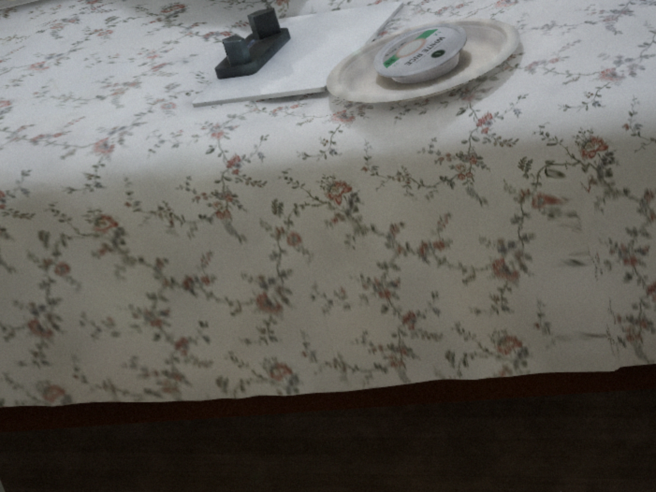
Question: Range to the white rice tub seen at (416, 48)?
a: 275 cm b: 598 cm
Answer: a

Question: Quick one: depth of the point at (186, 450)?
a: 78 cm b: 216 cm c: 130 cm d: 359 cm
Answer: d

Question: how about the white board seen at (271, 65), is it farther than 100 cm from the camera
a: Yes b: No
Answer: a

